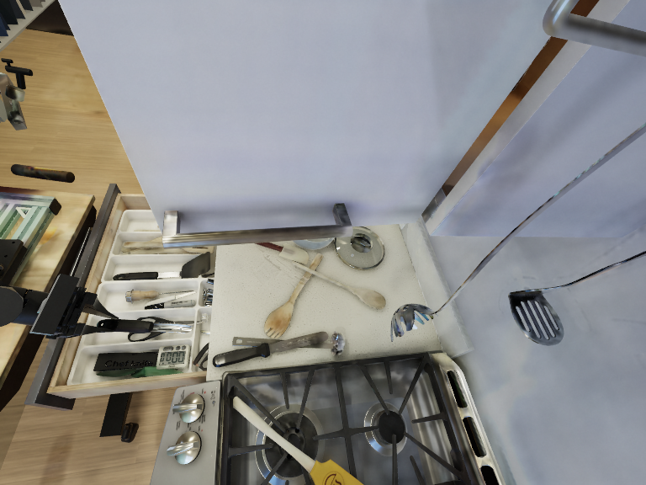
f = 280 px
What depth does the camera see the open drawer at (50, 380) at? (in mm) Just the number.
658

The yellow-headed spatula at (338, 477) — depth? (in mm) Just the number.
562

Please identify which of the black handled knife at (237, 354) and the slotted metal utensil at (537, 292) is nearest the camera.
slotted metal utensil

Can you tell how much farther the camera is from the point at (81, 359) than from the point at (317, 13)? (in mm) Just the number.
579

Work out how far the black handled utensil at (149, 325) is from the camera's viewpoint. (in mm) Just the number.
609

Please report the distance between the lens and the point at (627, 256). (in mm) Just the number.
425

